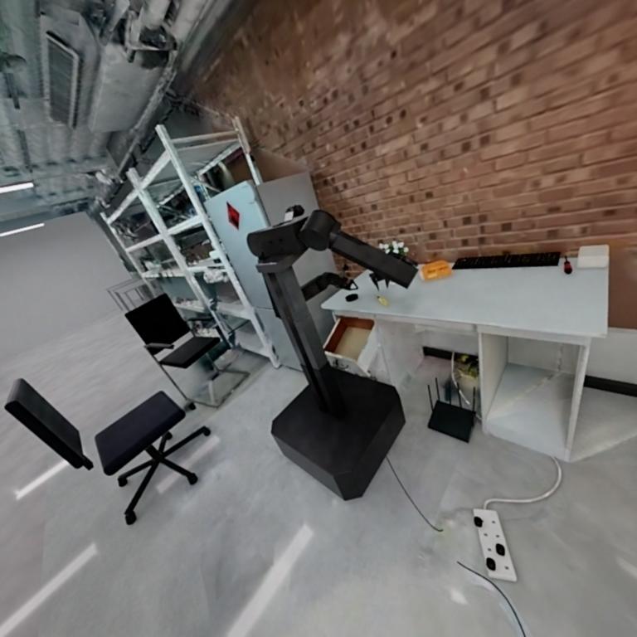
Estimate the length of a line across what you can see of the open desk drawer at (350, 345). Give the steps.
True span ≈ 32.8 cm
Edge pixels: (344, 369), (359, 317)
Span in pixels = sqrt((359 - 344)^2 + (369 - 317)^2) = 54 px
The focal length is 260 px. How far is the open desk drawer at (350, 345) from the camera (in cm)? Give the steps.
Depth = focal length * true span / span in pixels = 260 * 32.8 / 54 = 157.9 cm
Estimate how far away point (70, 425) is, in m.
1.53
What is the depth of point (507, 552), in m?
0.95
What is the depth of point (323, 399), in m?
1.47
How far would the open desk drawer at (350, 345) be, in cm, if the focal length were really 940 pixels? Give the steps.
Depth = focal length * true span / span in pixels = 940 * 32.8 / 54 = 571.0 cm
